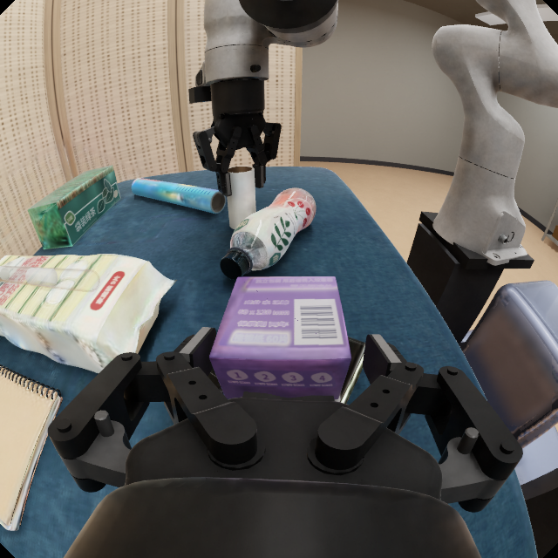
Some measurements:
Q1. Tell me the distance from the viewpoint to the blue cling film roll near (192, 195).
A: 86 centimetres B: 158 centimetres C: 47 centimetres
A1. C

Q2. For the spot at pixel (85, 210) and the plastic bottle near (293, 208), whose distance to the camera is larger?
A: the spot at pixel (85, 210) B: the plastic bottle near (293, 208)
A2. A

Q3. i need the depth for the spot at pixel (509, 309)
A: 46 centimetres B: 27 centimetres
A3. B

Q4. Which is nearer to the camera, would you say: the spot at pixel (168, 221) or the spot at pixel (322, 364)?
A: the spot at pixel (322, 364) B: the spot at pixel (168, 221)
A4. A

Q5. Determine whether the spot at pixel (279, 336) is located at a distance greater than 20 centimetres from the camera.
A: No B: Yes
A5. A

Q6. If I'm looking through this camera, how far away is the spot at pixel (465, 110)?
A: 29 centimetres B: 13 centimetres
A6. A

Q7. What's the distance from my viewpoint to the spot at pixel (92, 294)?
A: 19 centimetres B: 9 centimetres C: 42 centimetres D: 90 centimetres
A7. A

